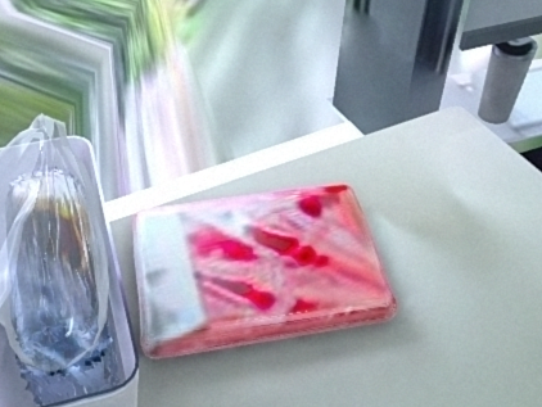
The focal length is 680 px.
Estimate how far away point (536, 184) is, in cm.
69.9
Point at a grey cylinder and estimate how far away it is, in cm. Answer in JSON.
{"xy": [496, 93], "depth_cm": 126.1}
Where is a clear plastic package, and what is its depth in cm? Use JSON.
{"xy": [40, 181], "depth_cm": 47.8}
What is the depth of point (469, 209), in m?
0.672
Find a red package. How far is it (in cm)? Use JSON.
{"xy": [218, 259], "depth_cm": 58.6}
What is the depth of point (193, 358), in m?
0.550
